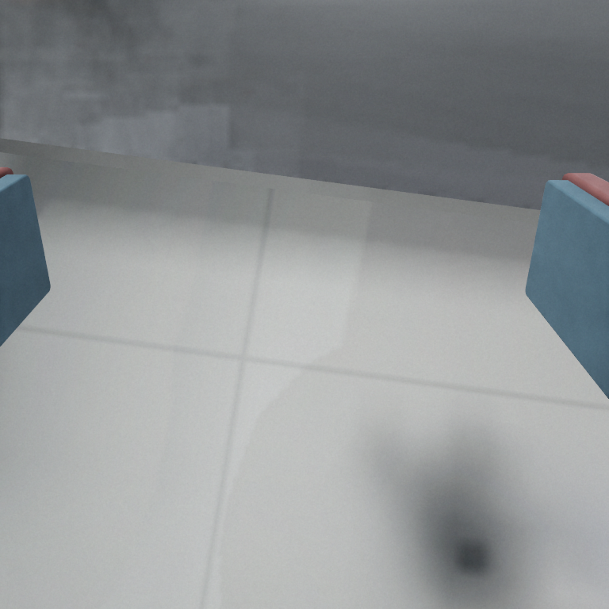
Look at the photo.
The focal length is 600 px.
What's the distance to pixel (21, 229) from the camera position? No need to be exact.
roughly 9 cm
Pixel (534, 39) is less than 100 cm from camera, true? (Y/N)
Y
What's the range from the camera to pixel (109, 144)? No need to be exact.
roughly 61 cm
